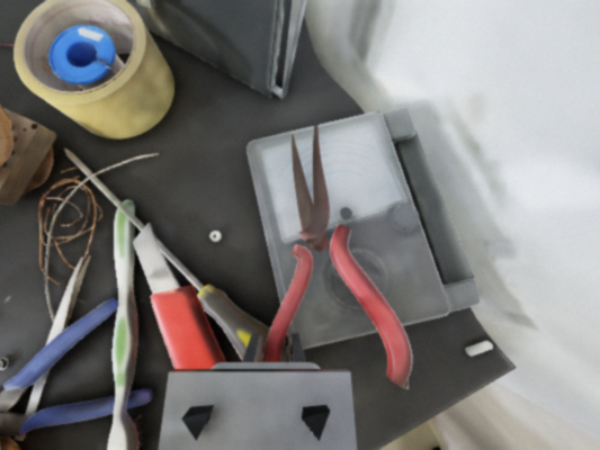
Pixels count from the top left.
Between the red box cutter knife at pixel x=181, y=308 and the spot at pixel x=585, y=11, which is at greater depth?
The red box cutter knife at pixel x=181, y=308.
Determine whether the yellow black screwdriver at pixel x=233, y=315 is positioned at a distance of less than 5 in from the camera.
No.
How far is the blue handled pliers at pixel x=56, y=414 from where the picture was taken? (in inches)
6.6 in.
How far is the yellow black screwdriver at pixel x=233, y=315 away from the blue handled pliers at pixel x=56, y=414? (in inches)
6.0 in.
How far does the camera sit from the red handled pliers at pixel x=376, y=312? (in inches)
5.1 in.
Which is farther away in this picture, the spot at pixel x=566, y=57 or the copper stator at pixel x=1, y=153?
The copper stator at pixel x=1, y=153.
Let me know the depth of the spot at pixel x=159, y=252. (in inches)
7.4 in.
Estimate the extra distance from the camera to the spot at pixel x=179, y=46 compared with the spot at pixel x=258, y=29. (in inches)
1.7 in.
